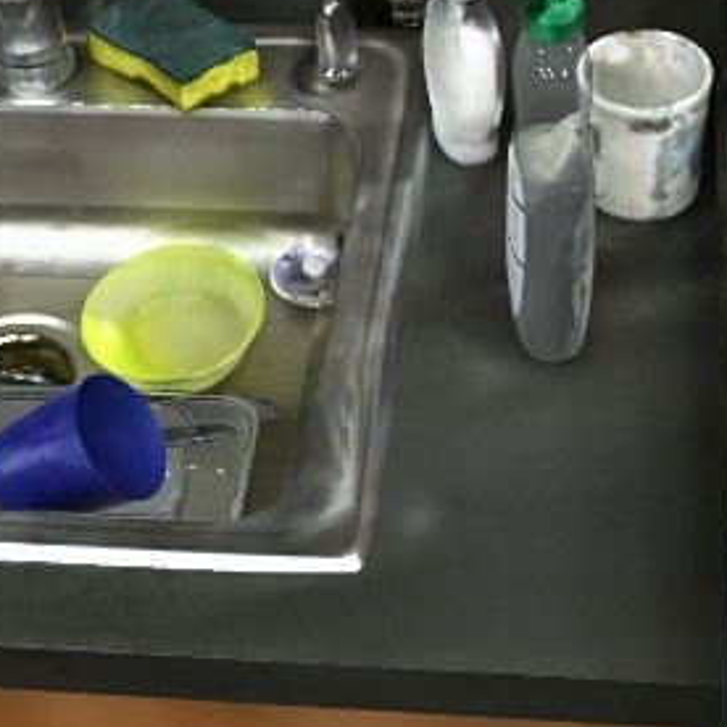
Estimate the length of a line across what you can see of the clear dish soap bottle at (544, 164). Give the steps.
Physical size ≈ 4.5 cm
Edges: (508, 164), (592, 164)
Size in pixels = 592 − 508 = 84 px
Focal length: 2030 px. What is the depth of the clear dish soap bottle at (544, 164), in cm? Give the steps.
Depth = focal length × physical size / size in pixels = 2030 × 4.5 / 84 = 108.8 cm
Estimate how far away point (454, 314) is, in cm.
120.8
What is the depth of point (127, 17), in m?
1.380
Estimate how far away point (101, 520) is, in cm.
111.6
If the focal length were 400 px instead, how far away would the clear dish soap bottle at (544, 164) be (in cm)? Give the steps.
Depth = focal length × physical size / size in pixels = 400 × 4.5 / 84 = 21.4 cm
